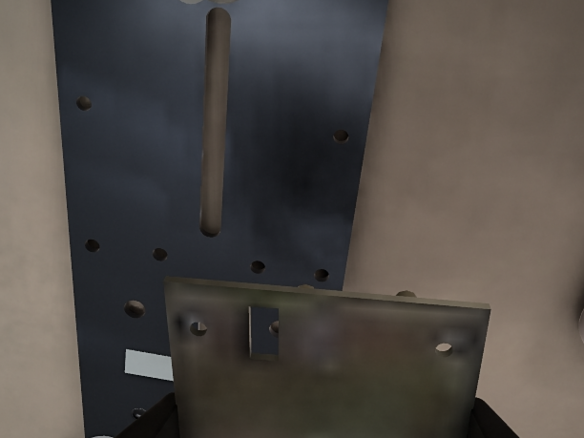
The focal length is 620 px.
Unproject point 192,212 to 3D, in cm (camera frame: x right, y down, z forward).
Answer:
(-2.5, -0.2, 15.8)

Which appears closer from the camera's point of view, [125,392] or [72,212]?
[72,212]

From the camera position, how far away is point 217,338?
0.099 meters

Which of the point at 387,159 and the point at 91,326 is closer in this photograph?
the point at 387,159

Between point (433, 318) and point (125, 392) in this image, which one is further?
point (125, 392)

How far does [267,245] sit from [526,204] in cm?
6.6

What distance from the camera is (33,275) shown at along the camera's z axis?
0.177 metres

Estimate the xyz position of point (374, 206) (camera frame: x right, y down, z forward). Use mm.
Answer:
(21, -3, 157)

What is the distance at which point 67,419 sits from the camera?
202 millimetres

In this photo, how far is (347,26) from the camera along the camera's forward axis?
0.435 ft

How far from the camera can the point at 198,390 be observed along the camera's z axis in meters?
0.104

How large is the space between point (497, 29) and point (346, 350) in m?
0.081

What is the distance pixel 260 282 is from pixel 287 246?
1.4cm

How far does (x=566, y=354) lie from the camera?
0.172 meters

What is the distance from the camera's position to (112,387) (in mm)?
188

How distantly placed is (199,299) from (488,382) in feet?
0.380

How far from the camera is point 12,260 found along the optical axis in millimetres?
175

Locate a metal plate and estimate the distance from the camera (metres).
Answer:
[375,387], 0.100 metres
